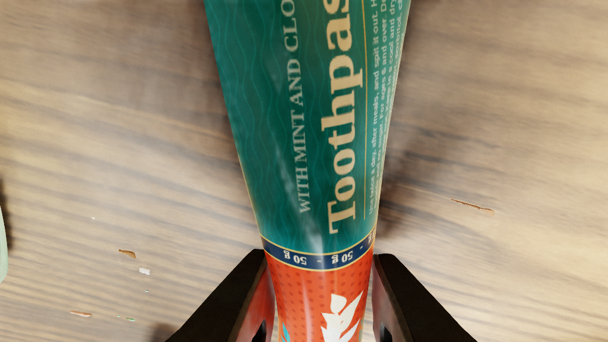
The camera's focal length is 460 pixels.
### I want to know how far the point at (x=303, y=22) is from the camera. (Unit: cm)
Maybe 6.1cm.

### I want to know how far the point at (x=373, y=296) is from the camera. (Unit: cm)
Maybe 10.0cm.

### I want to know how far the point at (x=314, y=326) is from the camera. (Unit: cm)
Maybe 9.2cm.

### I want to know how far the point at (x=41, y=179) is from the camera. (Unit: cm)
Maybe 10.3cm.

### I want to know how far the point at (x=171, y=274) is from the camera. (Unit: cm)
Maybe 11.9cm.

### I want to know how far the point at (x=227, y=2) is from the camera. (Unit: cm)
Maybe 5.9cm.

